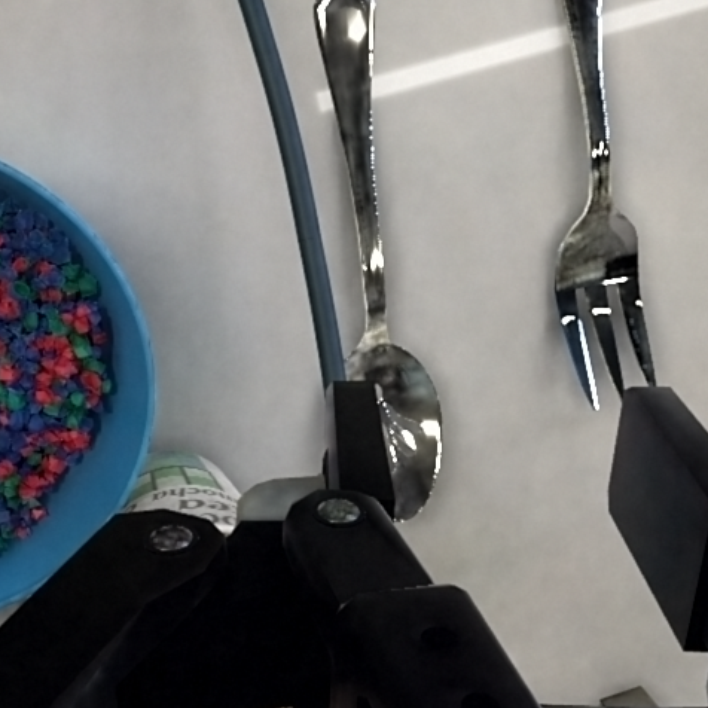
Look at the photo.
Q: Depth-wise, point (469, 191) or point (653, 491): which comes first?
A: point (653, 491)
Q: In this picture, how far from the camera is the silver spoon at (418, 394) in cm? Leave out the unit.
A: 48.7
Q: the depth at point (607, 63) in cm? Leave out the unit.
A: 47.7
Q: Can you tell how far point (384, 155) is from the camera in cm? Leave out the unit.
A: 46.3
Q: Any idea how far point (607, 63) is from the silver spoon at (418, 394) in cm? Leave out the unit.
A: 15.7
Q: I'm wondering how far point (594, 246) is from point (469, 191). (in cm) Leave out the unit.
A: 6.1
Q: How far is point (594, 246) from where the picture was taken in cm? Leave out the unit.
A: 49.2
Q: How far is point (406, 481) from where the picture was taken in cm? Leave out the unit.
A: 48.4
